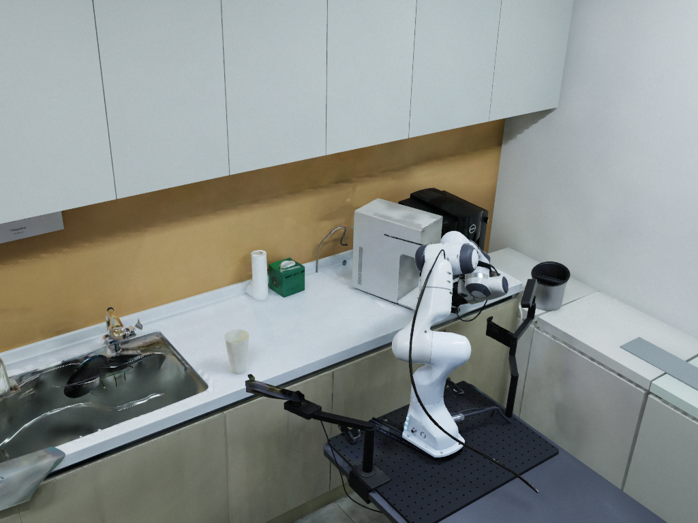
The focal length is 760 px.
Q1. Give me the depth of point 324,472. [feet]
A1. 10.4 ft

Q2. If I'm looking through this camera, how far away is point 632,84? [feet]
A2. 10.7 ft

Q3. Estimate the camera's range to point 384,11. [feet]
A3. 9.2 ft

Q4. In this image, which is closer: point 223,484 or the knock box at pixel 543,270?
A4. point 223,484

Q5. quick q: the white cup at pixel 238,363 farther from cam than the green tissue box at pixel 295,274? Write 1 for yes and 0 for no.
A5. 0

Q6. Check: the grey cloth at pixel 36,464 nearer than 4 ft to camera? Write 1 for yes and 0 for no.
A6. 0

